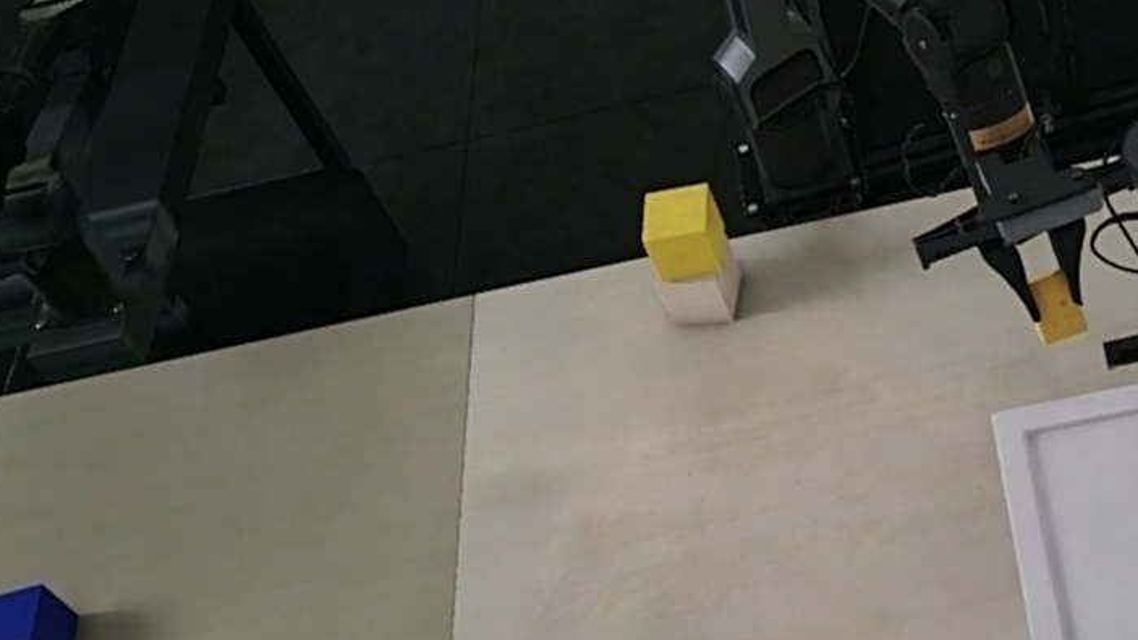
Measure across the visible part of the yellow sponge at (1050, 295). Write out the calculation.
True span ≈ 5.3 cm
Edge pixels: (1043, 272), (1065, 338)
Apparent span = sqrt((1065 - 1043)^2 + (338 - 272)^2) = 70 px
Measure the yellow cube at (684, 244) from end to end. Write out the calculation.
True span ≈ 8.2 cm
Edge pixels: (676, 189), (690, 277)
Apparent span = sqrt((690 - 676)^2 + (277 - 189)^2) = 89 px
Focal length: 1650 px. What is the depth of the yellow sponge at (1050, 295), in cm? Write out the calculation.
Distance = focal length * true span / apparent span = 1650 * 5.3 / 70 = 124.9 cm
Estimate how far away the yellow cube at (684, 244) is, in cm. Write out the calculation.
Distance = focal length * true span / apparent span = 1650 * 8.2 / 89 = 152.0 cm
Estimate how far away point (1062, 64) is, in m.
1.614
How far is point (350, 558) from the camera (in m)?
1.506
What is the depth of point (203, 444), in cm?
164.2
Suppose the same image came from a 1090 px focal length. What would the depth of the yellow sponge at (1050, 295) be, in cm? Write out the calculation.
Distance = focal length * true span / apparent span = 1090 * 5.3 / 70 = 82.5 cm
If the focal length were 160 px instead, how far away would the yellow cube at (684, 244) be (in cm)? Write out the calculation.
Distance = focal length * true span / apparent span = 160 * 8.2 / 89 = 14.7 cm
